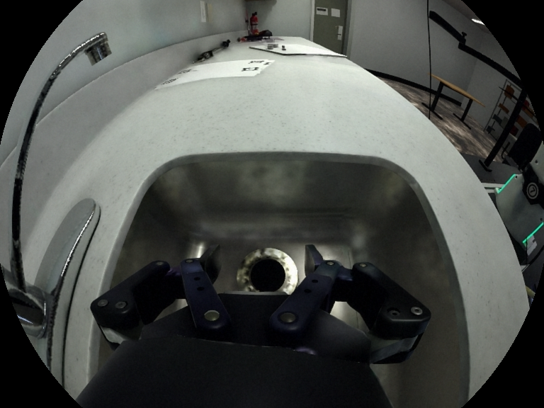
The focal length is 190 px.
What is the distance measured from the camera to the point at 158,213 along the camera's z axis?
19.4cm

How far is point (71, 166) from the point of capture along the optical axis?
18.2cm

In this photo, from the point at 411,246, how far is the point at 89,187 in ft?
1.216

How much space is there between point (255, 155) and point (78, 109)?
327 millimetres

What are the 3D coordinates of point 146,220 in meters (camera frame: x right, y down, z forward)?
(-0.132, 0.018, 0.172)

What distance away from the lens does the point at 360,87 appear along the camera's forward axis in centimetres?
31.5

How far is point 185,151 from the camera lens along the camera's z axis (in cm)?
17.7

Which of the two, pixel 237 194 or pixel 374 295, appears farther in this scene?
pixel 237 194

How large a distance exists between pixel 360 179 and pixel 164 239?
0.245 meters

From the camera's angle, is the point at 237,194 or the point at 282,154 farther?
the point at 237,194

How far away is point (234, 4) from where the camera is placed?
947 mm

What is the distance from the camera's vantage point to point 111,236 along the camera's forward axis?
11.6cm

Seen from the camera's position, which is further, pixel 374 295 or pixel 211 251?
pixel 211 251

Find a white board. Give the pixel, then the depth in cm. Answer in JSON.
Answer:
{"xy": [302, 53], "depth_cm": 54.6}

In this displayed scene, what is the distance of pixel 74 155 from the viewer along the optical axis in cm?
18.5

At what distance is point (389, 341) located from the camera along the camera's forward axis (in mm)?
48

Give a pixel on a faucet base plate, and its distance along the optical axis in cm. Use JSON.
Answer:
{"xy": [86, 219], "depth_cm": 11.1}

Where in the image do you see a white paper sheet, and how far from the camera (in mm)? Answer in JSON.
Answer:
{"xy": [220, 66], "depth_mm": 433}

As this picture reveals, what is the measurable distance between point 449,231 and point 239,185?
22.3 cm

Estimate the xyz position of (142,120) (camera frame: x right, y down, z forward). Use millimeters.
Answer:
(-215, -139, 245)
